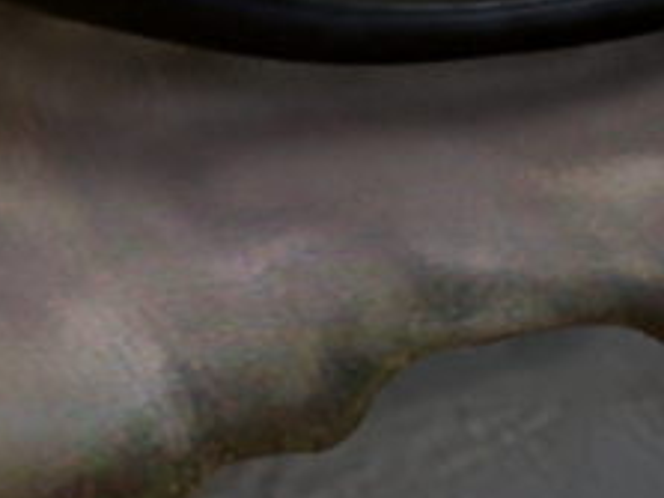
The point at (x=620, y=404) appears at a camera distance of 368 mm.
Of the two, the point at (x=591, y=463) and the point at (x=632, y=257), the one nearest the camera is the point at (x=632, y=257).
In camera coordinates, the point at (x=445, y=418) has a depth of 367 mm.
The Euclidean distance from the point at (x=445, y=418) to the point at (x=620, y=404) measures 15 mm.
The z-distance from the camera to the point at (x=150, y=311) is 323 mm.
